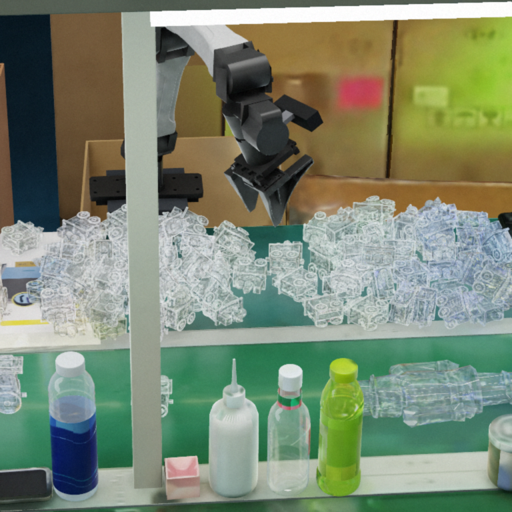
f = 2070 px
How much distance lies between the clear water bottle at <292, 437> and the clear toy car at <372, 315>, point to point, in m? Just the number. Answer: 0.45
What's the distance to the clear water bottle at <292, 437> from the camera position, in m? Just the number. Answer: 2.90
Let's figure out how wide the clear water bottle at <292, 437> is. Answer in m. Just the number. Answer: 0.06
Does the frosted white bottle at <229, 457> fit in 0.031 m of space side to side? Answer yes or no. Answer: no
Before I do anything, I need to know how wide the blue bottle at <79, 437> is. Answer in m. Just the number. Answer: 0.06
